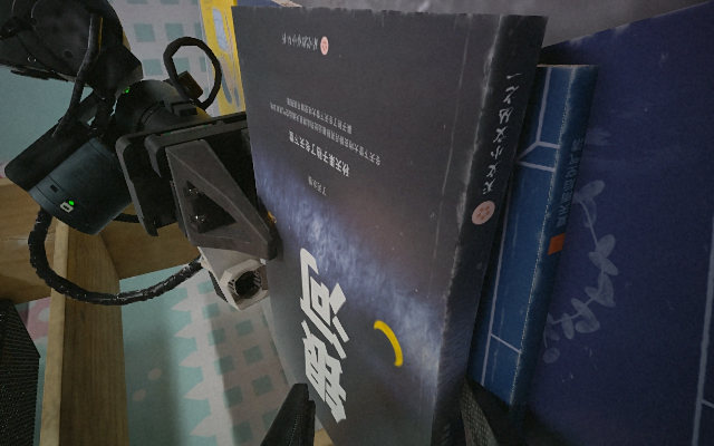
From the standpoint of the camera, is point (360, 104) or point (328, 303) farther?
point (328, 303)

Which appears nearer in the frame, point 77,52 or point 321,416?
point 321,416

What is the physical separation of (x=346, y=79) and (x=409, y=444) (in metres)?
0.130

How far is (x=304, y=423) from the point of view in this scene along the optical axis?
10.8 centimetres

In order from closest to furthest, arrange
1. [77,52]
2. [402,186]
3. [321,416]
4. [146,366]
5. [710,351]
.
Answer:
[710,351] < [402,186] < [321,416] < [77,52] < [146,366]

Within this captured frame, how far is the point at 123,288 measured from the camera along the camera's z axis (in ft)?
2.469

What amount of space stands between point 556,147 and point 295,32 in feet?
0.315

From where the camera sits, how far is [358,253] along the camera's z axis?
129mm

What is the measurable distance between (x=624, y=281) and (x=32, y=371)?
76.2cm

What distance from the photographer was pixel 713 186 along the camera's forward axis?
0.204ft

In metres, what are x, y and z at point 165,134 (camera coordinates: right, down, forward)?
(-0.111, -0.052, 0.220)

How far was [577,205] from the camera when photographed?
8.4 centimetres

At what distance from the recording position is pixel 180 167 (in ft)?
0.671

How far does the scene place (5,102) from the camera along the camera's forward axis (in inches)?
25.18

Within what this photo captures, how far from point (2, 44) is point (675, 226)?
0.337 metres

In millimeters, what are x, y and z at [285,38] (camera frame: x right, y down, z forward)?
(-26, -67, 137)

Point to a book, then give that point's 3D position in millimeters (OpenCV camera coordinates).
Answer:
(327,102), at (-10, -39, 123)

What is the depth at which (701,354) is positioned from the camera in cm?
7.0
